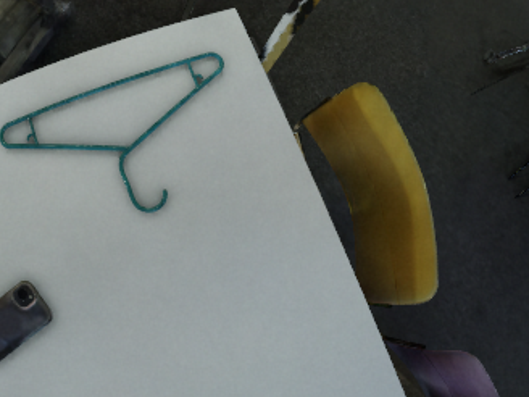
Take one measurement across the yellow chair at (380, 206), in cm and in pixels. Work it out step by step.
True span ≈ 47.8 cm
Edge pixels: (333, 97), (423, 303)
Span in the image = √((423 - 333)² + (303 - 97)²) = 225 px
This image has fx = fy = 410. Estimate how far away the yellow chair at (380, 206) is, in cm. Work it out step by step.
Distance from the camera = focal length · true span / span in the image = 410 · 47.8 / 225 = 87.1 cm
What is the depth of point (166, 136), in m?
0.675
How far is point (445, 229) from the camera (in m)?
1.682
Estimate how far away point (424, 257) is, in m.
0.783
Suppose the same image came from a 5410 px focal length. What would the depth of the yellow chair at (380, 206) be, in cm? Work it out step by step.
Distance from the camera = focal length · true span / span in the image = 5410 · 47.8 / 225 = 1149.3 cm
